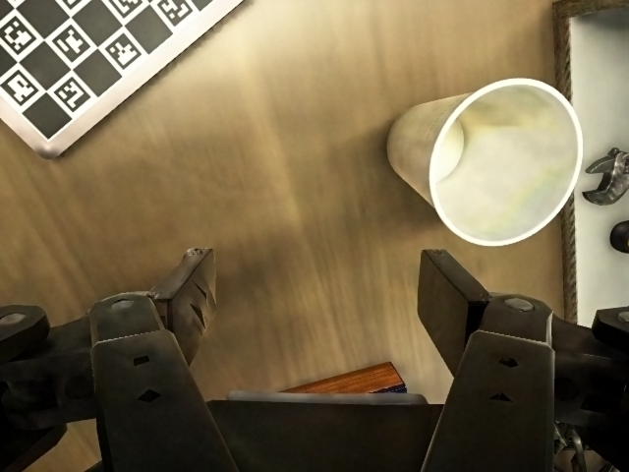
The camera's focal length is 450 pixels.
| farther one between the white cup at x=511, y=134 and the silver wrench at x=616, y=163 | The silver wrench. |
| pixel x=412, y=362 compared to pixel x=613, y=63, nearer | Pixel x=613, y=63. |
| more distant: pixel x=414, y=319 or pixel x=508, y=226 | Pixel x=414, y=319. |
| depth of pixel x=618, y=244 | 37 cm. |
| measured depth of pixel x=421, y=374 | 41 cm. |
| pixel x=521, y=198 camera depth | 28 cm. |
